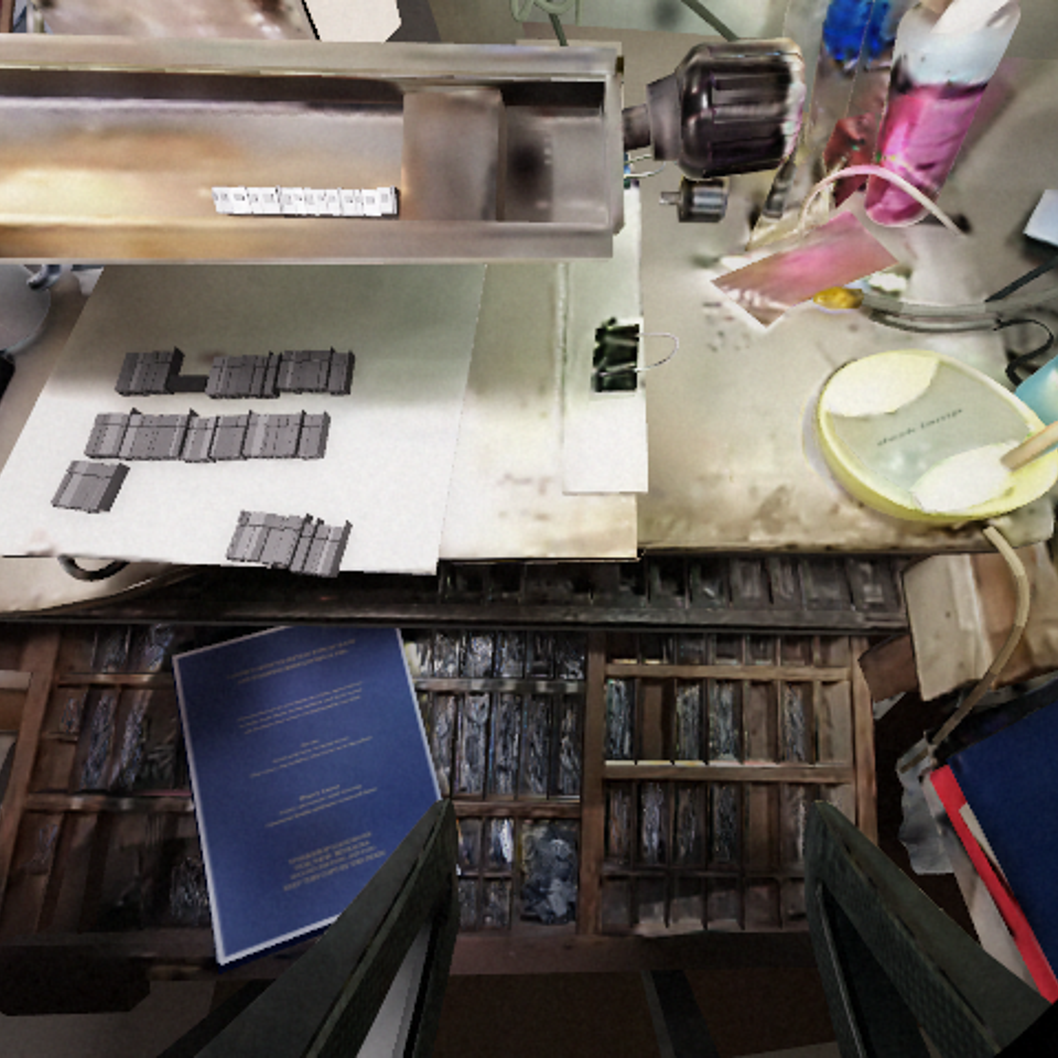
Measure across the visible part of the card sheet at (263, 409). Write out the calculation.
Real span ≈ 21.1 cm
Endpoints: (37, 399), (460, 419)
Apparent span = √((460 − 37)² + (419 − 399)²) = 423 px
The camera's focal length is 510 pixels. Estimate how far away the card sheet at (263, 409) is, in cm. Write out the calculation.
Depth = focal length × real span ÷ apparent span = 510 × 21.1 ÷ 423 = 25.4 cm
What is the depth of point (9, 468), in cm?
24.4
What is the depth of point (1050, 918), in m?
0.41
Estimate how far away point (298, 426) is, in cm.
25.0
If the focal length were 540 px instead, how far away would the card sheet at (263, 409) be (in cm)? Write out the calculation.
Depth = focal length × real span ÷ apparent span = 540 × 21.1 ÷ 423 = 26.9 cm
